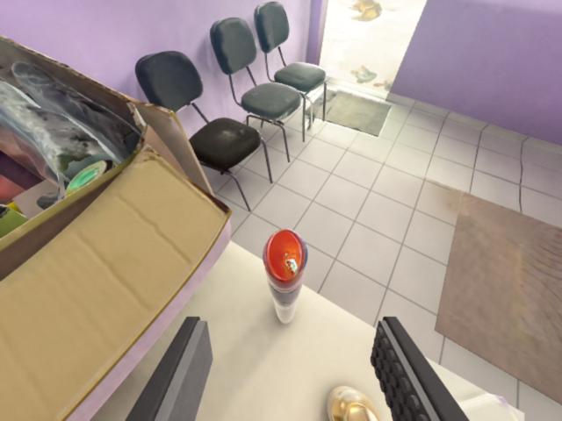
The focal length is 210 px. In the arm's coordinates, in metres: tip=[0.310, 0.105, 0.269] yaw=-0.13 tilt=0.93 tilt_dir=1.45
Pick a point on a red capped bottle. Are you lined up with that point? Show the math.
Red capped bottle: pixel (283, 274)
Spot straight below the gripper: (284, 341)
Gap right in the image ≈ -0.002 m
Gap up in the image ≈ 0.037 m
Image right, in the arm's axes = (cos(yaw), sin(yaw)) = (cos(-0.13), sin(-0.13)) = (0.992, -0.130)
Image up, in the arm's axes = (-sin(yaw), cos(yaw)) = (0.130, 0.992)
Move = gap right * image right + gap up * image up = -0.002 * (0.992, -0.130) + 0.037 * (0.130, 0.992) = (0.003, 0.037) m
Target = tip + move = (0.310, 0.105) + (0.003, 0.037) = (0.313, 0.142) m
Distance to move = sqrt(0.003^2 + 0.037^2) = 0.037 m
Lined up (within 0.02 m)? 0.037 >= 0.02, so no
